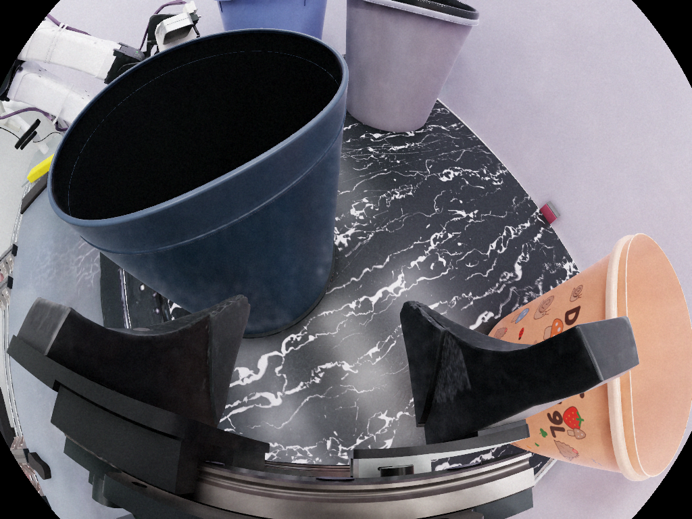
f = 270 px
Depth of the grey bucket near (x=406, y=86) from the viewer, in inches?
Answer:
15.3 in
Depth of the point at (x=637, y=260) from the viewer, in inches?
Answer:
6.8 in
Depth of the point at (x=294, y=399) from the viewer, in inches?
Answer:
11.4 in
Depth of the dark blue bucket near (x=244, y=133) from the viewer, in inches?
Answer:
11.5 in
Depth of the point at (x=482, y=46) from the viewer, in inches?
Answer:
15.8 in
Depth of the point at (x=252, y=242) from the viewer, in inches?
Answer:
5.3 in
